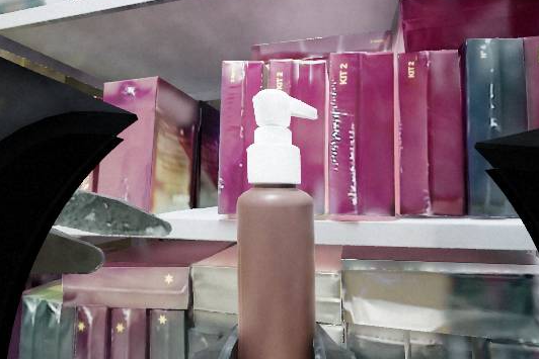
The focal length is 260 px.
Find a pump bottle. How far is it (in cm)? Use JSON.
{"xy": [289, 328], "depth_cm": 9.8}
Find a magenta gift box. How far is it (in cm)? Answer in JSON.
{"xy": [366, 97], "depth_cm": 32.2}
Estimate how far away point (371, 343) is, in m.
0.357
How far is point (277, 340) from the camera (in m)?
0.097
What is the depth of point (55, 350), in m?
0.406
